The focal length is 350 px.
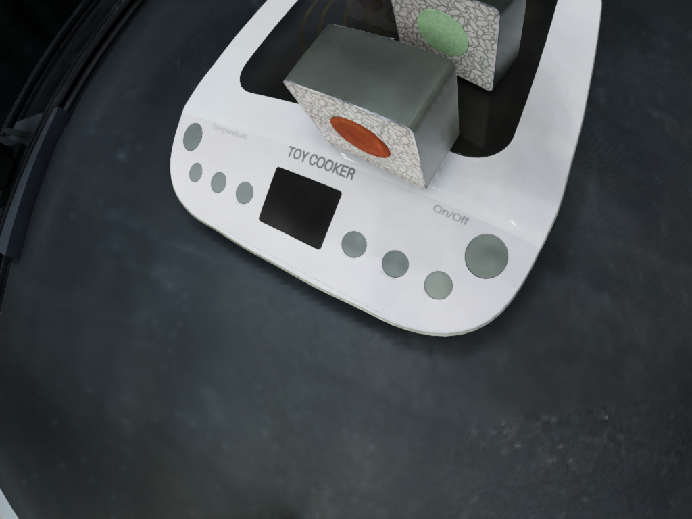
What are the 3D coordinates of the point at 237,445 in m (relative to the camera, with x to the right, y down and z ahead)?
(-0.047, 0.080, 0.133)

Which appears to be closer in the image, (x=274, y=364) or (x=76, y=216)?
(x=274, y=364)

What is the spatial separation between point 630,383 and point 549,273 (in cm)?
5.6

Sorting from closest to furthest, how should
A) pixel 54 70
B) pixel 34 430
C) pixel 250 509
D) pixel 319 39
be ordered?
1. pixel 319 39
2. pixel 250 509
3. pixel 34 430
4. pixel 54 70

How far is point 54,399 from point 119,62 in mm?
276

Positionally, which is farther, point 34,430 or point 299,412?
point 34,430

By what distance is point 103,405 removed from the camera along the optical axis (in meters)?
0.158

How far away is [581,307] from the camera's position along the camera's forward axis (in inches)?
4.35

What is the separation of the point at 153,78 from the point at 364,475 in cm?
27.5

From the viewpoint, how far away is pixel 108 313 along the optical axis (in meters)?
0.169

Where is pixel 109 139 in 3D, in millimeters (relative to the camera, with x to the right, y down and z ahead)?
(-170, -86, 205)

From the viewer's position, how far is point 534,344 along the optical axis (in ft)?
0.371

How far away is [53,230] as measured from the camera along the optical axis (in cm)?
20.5

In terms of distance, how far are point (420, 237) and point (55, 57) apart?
0.520 metres

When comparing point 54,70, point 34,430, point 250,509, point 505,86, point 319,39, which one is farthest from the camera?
point 54,70

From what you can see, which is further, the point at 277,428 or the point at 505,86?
the point at 277,428

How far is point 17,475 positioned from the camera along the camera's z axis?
176mm

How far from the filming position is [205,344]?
14.7 cm

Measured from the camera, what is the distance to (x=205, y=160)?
133mm

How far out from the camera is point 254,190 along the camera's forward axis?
124 millimetres

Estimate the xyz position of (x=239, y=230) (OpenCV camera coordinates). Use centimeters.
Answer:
(-4.0, -1.1, 12.8)

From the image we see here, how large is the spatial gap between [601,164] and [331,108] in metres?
0.118

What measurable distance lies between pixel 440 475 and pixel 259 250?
0.352 feet
